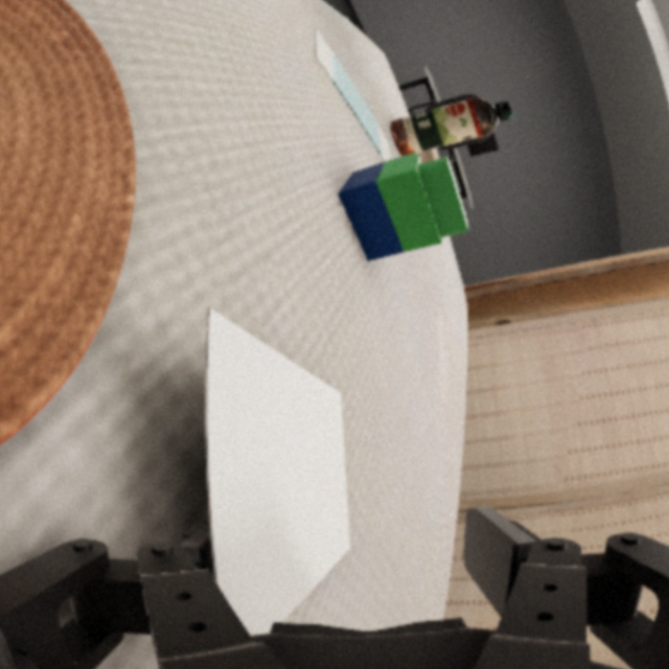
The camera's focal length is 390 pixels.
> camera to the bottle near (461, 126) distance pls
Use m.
I'd estimate 0.507 m.
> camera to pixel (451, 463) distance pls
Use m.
I'd estimate 0.497 m.
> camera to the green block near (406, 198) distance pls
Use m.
I'd estimate 0.274 m.
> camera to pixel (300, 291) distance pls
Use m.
I'd estimate 0.208 m.
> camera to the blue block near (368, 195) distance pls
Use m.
I'd estimate 0.280 m.
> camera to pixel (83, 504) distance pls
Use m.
I'd estimate 0.080 m.
